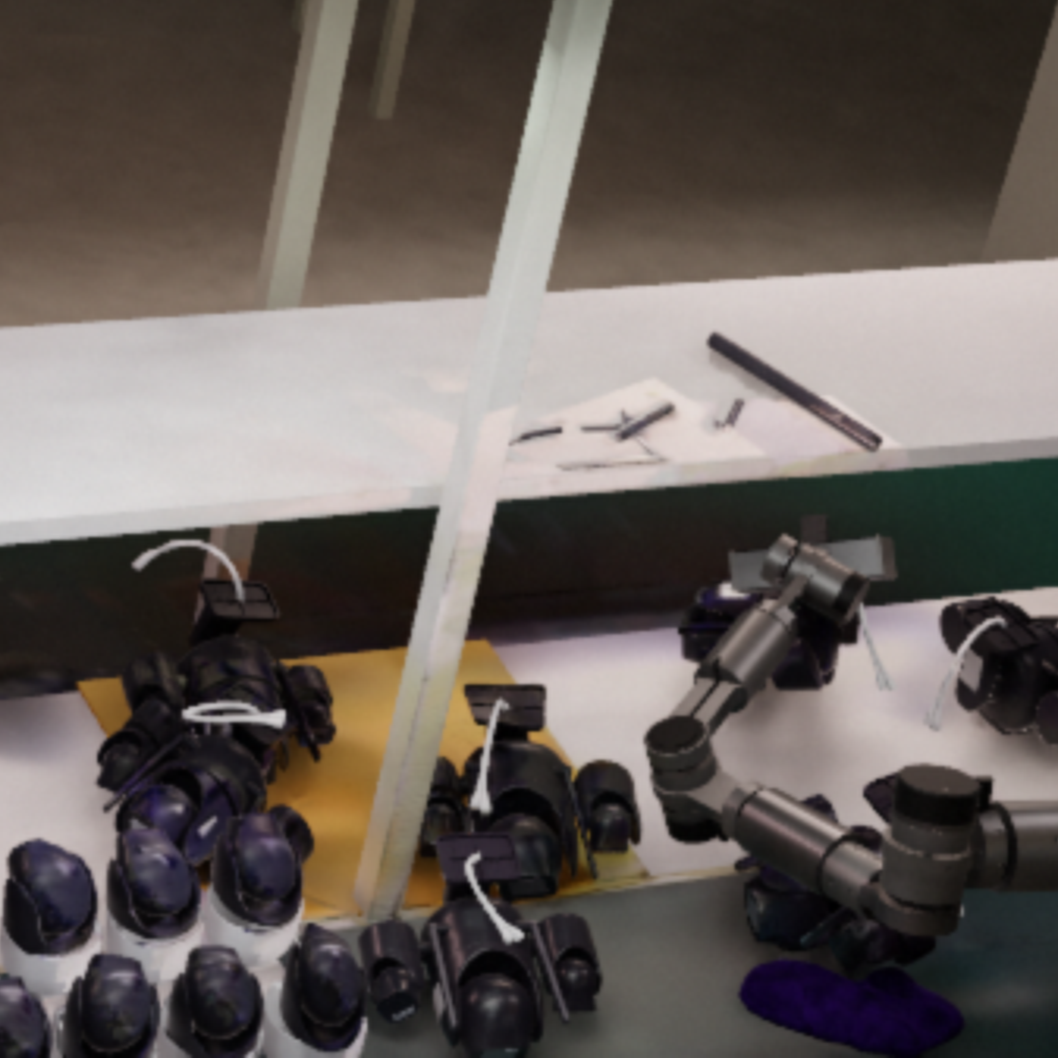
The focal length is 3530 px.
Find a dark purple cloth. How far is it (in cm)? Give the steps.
Pixel: (864, 1018)
Edges: (741, 1000), (963, 1017)
Apparent size = sqrt((963 - 741)^2 + (1017 - 1000)^2) = 223 px
True size: about 22.3 cm
Distance from the camera = focal length * true size / apparent size = 3530 * 22.3 / 223 = 353.0 cm
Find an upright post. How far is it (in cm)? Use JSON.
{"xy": [510, 359], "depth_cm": 316.9}
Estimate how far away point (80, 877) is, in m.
3.232
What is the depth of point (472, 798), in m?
3.437
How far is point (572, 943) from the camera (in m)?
3.346
